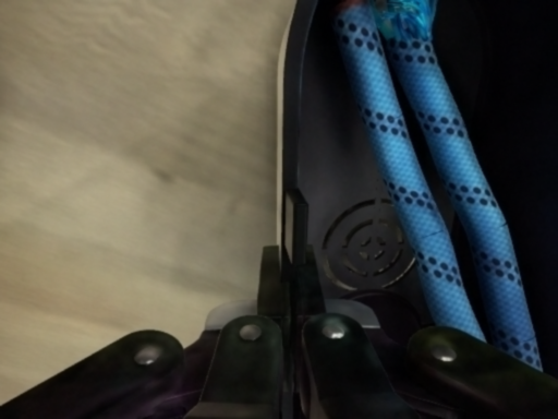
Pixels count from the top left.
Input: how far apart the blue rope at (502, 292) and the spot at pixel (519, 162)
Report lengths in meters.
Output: 0.045 meters
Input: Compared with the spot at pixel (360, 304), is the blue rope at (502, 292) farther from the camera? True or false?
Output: true
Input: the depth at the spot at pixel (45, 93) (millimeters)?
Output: 139 millimeters
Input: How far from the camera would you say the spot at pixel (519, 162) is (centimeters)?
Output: 13.0 centimeters
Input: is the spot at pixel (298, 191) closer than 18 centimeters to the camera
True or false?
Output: true
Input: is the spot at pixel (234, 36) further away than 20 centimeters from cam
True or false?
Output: false
